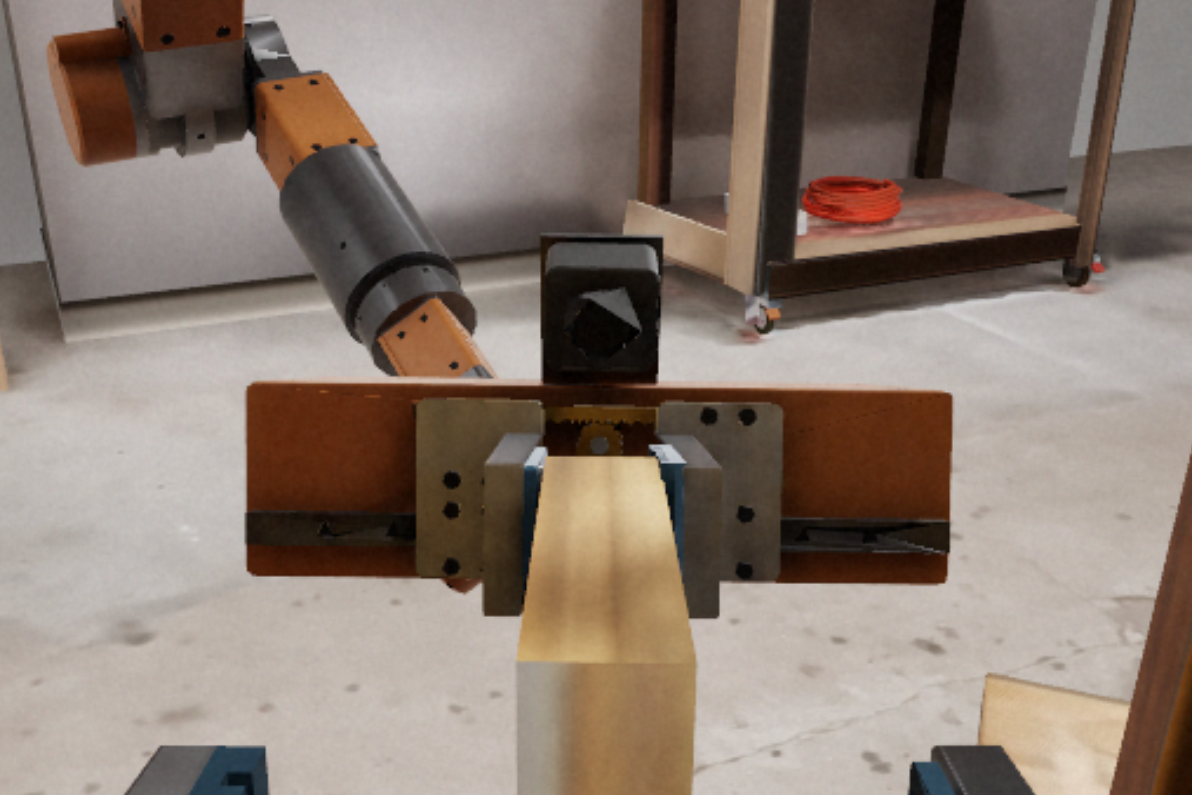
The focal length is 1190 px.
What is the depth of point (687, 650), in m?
0.12
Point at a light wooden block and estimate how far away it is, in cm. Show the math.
Pixel: (586, 706)
Opposite edges: (517, 712), (695, 712)
Apparent size = 695 - 517 = 178 px
Physical size ≈ 1.8 cm
Depth = focal length * physical size / apparent size = 1190 * 1.8 / 178 = 12.0 cm
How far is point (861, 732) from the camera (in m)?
1.32
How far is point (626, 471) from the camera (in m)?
0.18
